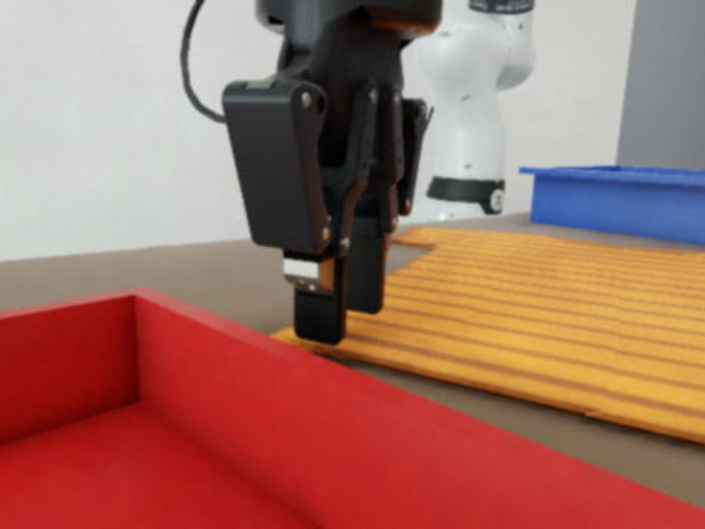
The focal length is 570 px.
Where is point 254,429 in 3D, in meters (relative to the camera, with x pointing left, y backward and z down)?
(0.026, -0.153, 0.044)

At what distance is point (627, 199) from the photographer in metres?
0.647

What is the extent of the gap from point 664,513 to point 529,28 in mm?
924

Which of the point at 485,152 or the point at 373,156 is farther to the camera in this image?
the point at 485,152

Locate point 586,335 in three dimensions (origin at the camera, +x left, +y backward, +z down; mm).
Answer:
(-116, -285, 35)

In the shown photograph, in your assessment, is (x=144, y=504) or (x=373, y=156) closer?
(x=144, y=504)

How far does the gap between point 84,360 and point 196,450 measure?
48 millimetres

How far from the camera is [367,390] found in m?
0.124

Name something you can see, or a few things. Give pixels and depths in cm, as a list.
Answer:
- tub [619,194]: 65.4 cm

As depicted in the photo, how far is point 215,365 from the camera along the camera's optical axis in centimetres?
16.2

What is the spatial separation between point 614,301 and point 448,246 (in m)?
0.190

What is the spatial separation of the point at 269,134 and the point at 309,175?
0.018 meters

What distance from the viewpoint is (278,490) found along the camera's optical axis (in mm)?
149

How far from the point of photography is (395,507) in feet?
0.395

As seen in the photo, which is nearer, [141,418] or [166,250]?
[141,418]

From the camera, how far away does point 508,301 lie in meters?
0.342

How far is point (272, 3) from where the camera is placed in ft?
0.671

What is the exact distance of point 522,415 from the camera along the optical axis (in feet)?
0.689
